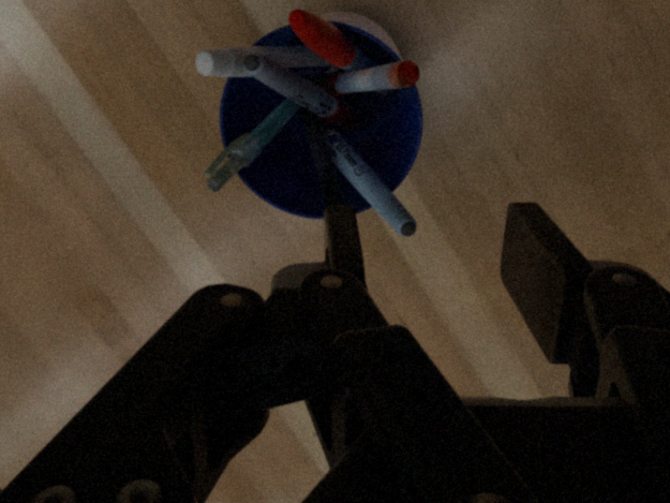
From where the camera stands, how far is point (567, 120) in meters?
0.339

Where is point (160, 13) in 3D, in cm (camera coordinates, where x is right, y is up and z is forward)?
(-9.3, 12.7, 33.1)

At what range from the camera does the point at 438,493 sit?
7.2cm

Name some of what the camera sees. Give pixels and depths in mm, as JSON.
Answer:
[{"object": "translucent writing utensil", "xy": [243, 156], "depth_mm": 257}, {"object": "white pen", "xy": [410, 73], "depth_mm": 196}, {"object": "marker", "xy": [298, 87], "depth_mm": 246}]

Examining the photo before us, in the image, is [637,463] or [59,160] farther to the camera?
[59,160]

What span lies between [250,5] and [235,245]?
14.1 cm

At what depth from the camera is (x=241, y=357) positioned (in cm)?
11.3

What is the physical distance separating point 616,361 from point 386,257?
0.939 feet

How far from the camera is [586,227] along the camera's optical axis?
1.199 feet

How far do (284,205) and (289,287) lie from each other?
151mm

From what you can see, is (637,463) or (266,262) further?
(266,262)

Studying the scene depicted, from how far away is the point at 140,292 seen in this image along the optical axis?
16.30 inches

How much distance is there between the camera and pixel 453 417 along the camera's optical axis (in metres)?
0.083

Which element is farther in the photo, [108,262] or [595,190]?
[108,262]

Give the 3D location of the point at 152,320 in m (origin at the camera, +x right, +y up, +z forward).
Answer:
(-0.121, -0.045, 0.423)

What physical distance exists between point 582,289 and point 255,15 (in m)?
0.252

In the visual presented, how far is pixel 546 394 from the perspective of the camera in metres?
0.417

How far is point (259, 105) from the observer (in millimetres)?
306
